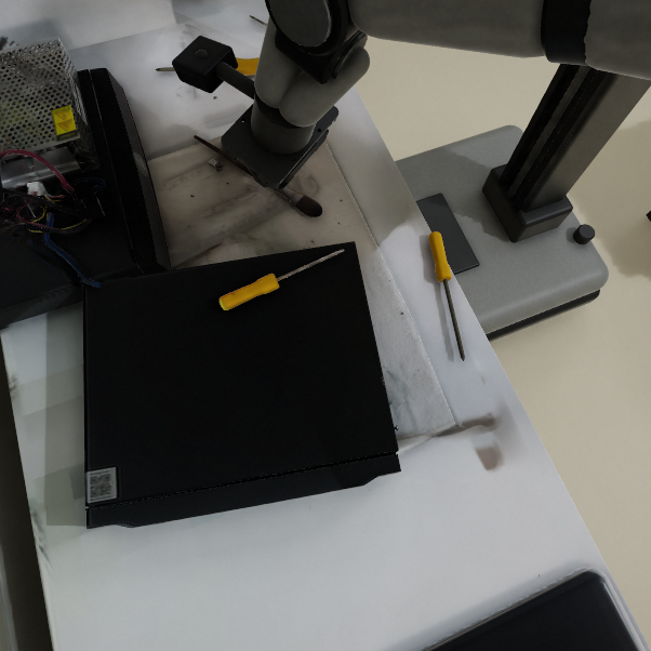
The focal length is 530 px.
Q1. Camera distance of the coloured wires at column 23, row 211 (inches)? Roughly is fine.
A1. Roughly 21 inches from the viewpoint.

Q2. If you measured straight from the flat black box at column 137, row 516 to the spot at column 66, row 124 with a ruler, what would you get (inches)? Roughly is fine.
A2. Close to 14 inches.

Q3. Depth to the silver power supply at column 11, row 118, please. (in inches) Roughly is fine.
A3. About 20 inches from the camera.

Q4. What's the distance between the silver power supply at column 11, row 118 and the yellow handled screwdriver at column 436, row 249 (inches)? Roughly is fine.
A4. Looks like 17 inches.

